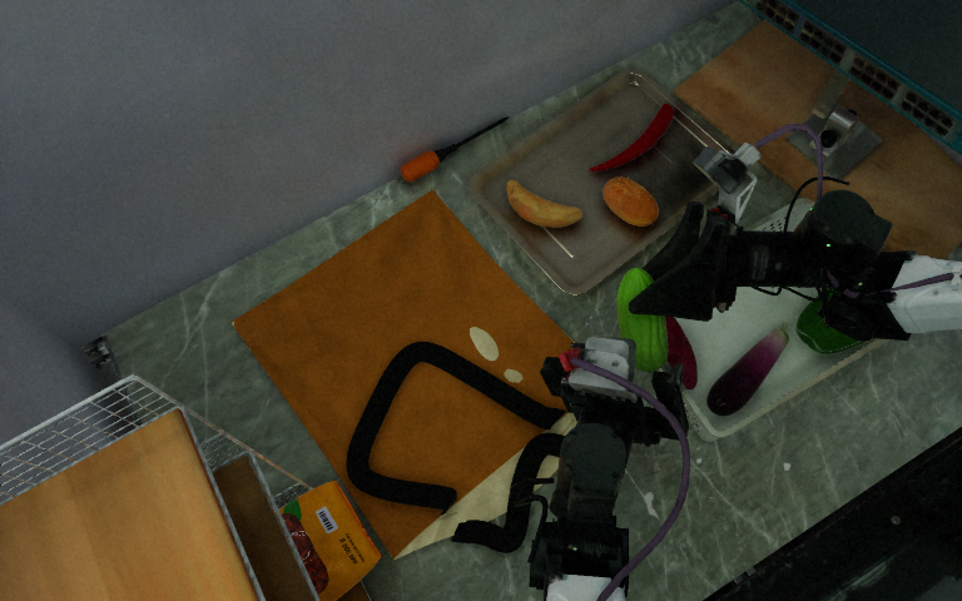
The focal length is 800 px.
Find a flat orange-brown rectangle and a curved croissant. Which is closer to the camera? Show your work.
Flat orange-brown rectangle: pixel (427, 456), depth ≈ 101.1 cm
Curved croissant: pixel (519, 194), depth ≈ 113.0 cm
Comparison: 101.1 < 113.0
Closer to the camera: flat orange-brown rectangle
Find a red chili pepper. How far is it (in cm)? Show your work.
Location: (654, 128)
Edge pixels: (606, 170), (673, 111)
Apparent size = √((673 − 606)² + (170 − 111)²) = 89 px
Actual size ≈ 13.6 cm
Distance = focal length × actual size / apparent size = 800 × 13.6 / 89 = 122.2 cm
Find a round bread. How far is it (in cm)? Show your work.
Location: (641, 202)
Edge pixels: (609, 180), (651, 222)
Apparent size = √((651 − 609)² + (222 − 180)²) = 59 px
Actual size ≈ 8.5 cm
Distance = focal length × actual size / apparent size = 800 × 8.5 / 59 = 115.3 cm
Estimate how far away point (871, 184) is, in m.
1.139
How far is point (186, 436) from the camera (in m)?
0.612
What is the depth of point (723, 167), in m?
0.769
